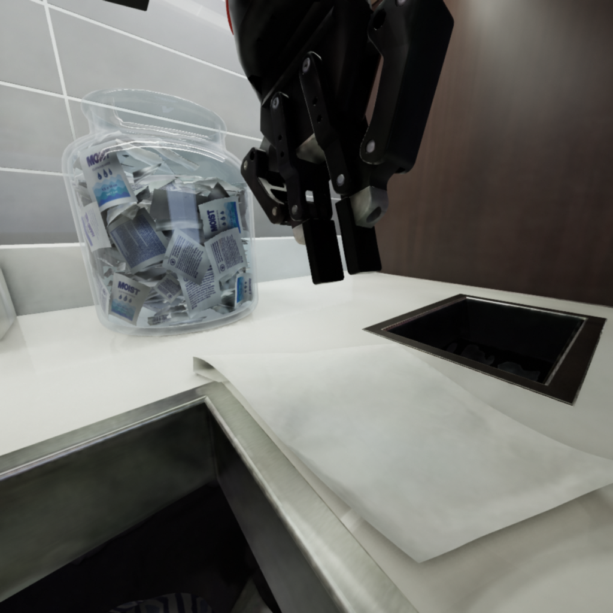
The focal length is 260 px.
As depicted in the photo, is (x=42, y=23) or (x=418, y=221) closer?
(x=42, y=23)

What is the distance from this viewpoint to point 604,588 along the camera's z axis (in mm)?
90

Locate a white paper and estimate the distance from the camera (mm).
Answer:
(419, 471), 129 mm

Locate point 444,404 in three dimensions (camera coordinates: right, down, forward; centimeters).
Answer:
(9.5, 6.8, 18.0)

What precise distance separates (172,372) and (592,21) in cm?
72.1

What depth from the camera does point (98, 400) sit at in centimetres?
19.2

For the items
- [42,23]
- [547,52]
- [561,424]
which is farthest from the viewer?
[547,52]

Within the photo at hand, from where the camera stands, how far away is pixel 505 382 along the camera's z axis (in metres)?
0.212

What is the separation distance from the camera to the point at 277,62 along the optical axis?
5.69 inches

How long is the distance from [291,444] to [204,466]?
125 millimetres

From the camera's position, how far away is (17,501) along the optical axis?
13.9cm

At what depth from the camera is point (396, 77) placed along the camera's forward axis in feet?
0.325

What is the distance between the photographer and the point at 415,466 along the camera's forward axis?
0.432ft

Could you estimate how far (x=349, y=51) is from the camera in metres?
0.115

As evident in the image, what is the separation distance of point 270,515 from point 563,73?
0.683 m

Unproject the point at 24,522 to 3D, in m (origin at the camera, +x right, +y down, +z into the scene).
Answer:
(-0.155, 0.118, 0.143)

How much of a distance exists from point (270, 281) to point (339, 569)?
1.892 feet

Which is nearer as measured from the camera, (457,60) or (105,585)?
(105,585)
